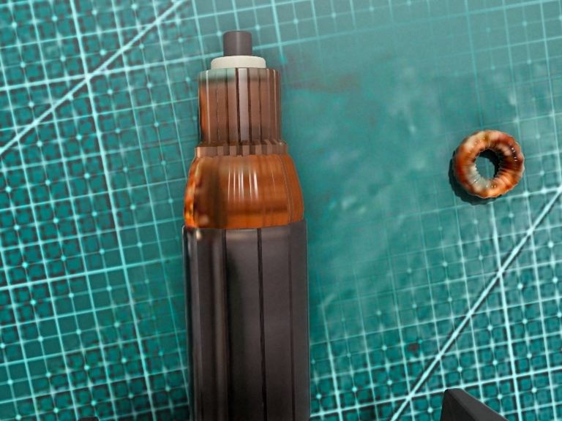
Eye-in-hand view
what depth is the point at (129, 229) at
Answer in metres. 0.148 m.
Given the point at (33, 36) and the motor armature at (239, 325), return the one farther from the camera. The point at (33, 36).
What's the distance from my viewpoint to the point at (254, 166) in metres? 0.122 m.
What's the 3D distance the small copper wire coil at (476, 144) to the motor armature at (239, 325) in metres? 0.075 m.
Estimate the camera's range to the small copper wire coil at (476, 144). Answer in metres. 0.144 m.
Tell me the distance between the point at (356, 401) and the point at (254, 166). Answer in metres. 0.076 m.
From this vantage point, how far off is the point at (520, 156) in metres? 0.145 m.
